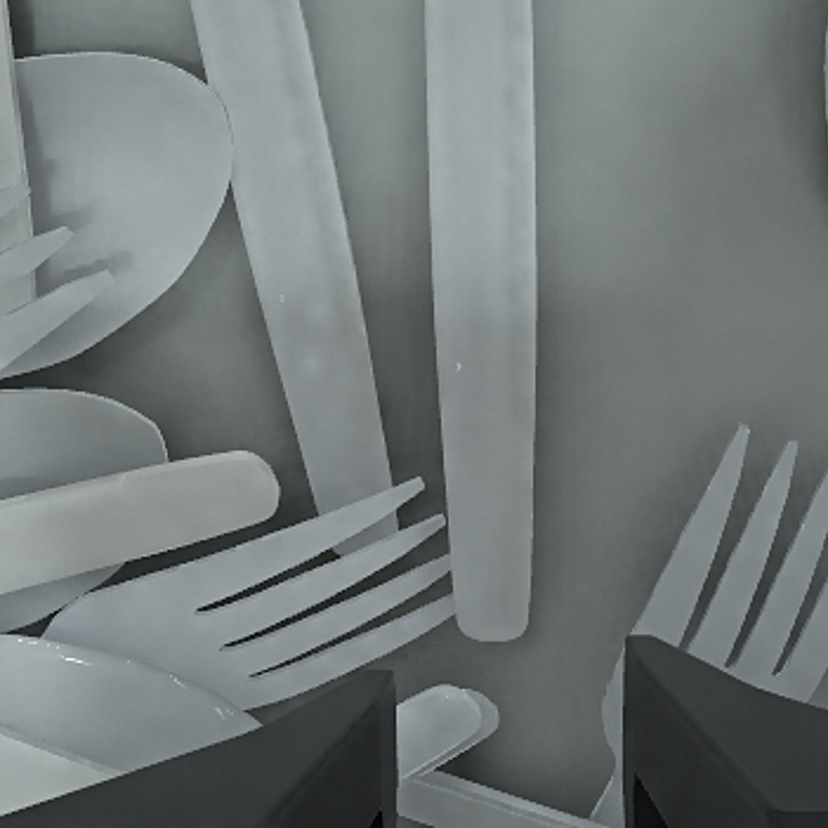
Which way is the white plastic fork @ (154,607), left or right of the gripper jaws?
Left.
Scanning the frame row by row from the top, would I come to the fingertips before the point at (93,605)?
No.
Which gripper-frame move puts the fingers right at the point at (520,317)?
Right by 0.1 cm, up by 2.3 cm, forward by 4.7 cm.
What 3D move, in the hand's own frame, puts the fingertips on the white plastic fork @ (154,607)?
Left by 4.4 cm, down by 1.7 cm, forward by 5.4 cm.
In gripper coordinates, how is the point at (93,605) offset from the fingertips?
Left by 5.2 cm, down by 1.7 cm, forward by 5.6 cm.
